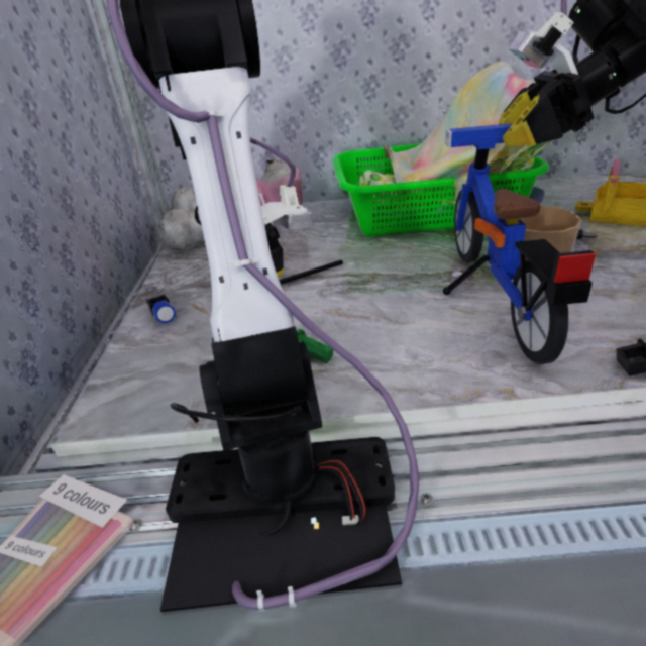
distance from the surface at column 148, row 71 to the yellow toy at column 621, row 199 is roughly 32.2 inches
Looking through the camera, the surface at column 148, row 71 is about 13.4 inches away.
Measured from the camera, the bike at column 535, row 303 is 20.7 inches away.
